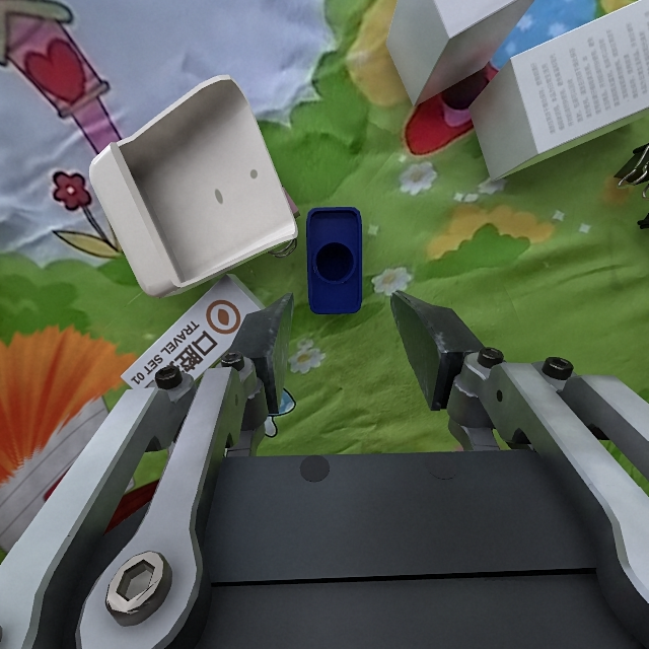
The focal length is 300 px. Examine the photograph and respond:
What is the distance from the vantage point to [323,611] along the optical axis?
0.032 meters

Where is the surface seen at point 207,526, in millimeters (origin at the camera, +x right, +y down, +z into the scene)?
(-15, 26, 38)

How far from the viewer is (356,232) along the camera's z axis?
14.0 cm

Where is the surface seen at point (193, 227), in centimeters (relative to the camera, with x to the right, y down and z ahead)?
(-6.4, -4.8, 14.8)

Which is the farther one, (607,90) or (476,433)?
(607,90)

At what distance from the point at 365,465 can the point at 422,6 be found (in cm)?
15.9

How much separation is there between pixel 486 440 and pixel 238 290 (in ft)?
0.397

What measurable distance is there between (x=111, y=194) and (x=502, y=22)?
6.78 inches

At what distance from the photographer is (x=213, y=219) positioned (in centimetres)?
14.3

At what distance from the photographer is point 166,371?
6.7 centimetres

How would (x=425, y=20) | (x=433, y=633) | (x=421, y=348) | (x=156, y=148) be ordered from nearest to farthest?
(x=433, y=633)
(x=421, y=348)
(x=425, y=20)
(x=156, y=148)

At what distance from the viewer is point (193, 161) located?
0.454 feet

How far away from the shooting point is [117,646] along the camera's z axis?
0.025m

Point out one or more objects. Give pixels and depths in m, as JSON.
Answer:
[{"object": "white box", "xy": [558, 107], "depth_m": 0.120}, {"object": "dark blue rectangular block", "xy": [323, 260], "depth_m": 0.158}, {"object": "black binder clip", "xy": [638, 174], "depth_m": 0.151}]

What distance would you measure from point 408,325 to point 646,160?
0.492ft

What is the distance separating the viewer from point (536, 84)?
4.68 inches

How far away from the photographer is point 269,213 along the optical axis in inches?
5.20

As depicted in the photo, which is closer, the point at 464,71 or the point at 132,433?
the point at 132,433
